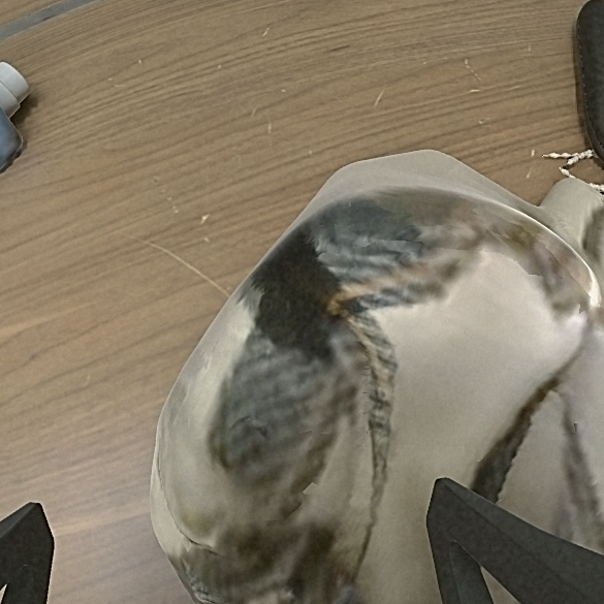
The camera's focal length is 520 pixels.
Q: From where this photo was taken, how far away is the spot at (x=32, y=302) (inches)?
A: 9.6 inches
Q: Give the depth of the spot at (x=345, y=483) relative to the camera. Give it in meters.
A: 0.159 meters
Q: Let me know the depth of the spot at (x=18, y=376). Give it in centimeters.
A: 23.0 centimeters
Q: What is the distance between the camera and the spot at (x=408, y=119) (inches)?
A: 11.3 inches
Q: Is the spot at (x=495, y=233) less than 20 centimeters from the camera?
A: yes
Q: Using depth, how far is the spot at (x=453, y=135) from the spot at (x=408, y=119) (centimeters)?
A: 2.8 centimeters
